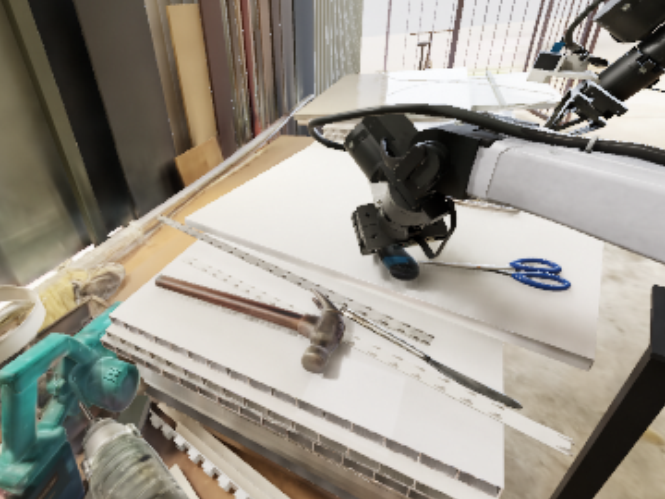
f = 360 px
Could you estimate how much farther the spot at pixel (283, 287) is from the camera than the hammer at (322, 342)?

That's about 11.8 cm.

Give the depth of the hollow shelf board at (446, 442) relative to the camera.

It's roughly 39.4 cm from the lens.

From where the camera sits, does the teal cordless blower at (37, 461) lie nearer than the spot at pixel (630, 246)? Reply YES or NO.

NO

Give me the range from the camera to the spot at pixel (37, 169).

About 113.7 cm from the camera.

